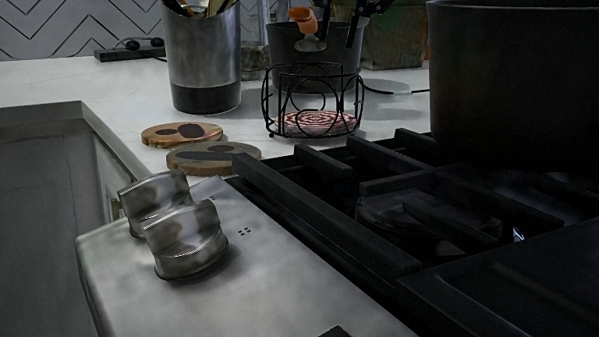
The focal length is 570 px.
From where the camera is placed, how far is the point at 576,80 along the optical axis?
420 mm

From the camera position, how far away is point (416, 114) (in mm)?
812

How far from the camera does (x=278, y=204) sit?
0.465 meters

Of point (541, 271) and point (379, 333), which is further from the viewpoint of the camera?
point (541, 271)

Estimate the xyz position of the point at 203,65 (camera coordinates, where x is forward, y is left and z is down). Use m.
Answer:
(0.775, 0.131, -0.141)

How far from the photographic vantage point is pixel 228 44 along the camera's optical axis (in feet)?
2.603

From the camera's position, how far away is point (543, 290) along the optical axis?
0.976ft

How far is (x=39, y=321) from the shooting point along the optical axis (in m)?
1.019

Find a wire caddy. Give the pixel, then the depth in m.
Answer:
(340, 107), 0.646 m

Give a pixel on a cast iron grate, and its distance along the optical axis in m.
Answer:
[519, 215], 0.388 m

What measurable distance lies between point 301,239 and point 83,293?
77.2 centimetres

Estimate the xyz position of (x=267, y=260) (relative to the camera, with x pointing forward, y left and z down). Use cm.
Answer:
(37.3, 2.1, 6.1)

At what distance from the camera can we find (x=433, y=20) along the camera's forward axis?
0.485 metres

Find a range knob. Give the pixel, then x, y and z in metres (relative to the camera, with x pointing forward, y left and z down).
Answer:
(184, 254), at (0.370, 0.075, 0.056)

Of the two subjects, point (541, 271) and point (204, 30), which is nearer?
point (541, 271)

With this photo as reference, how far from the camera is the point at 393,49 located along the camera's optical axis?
1.209 metres

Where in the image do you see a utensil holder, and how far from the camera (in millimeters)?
[218, 82], 797 millimeters

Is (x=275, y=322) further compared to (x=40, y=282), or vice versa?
(x=40, y=282)

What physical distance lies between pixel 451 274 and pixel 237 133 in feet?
1.458

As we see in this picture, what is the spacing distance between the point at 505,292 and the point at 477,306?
3.2 cm

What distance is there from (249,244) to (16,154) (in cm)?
67.7
